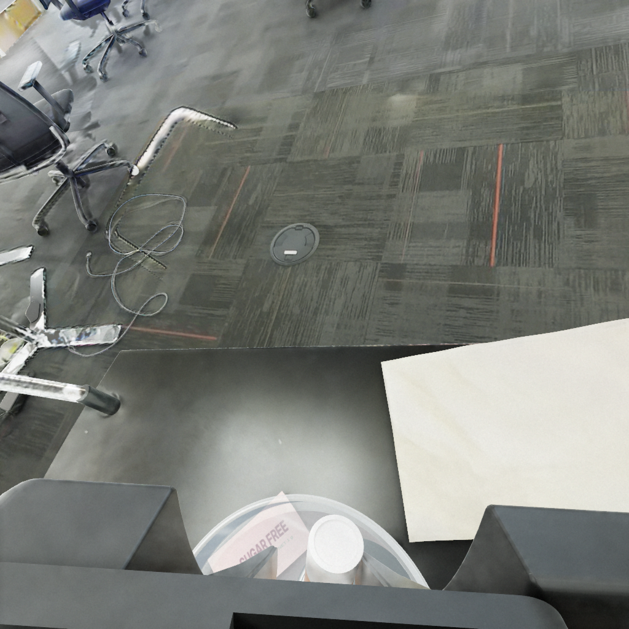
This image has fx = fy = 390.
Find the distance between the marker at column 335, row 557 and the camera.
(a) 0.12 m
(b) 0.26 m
(a) 0.12 m
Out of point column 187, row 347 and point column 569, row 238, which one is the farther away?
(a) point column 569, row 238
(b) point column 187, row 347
(b) point column 187, row 347
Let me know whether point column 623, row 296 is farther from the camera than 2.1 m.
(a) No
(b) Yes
(a) No
